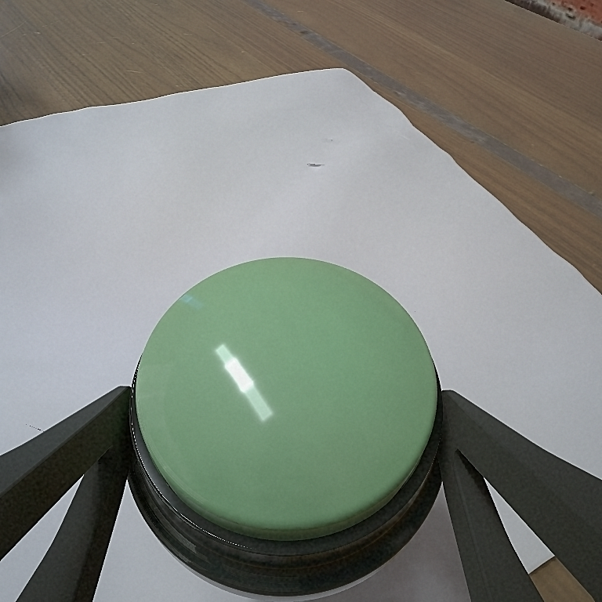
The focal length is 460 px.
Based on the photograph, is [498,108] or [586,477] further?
[498,108]

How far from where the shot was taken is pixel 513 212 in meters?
0.316

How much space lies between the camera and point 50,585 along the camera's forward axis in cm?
8.8

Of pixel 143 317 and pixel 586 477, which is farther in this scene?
pixel 143 317

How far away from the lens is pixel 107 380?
0.219m

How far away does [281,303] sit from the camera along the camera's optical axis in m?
0.108

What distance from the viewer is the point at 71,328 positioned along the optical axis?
0.788 feet

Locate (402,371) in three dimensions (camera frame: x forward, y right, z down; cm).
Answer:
(10.3, 2.3, 1.6)

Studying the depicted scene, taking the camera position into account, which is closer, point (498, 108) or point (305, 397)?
point (305, 397)

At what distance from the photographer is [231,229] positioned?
29.1 cm

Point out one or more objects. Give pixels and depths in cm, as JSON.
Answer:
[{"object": "green button", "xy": [245, 458], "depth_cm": 9.0}]

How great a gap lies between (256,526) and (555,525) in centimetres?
5.1

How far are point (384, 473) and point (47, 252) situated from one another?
252 millimetres

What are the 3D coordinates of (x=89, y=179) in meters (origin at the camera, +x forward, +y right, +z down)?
(0.315, -0.145, -0.083)

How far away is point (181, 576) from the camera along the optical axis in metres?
0.174

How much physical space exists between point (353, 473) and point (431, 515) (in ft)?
0.403

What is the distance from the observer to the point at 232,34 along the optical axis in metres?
0.467

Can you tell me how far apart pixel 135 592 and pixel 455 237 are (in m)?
0.252
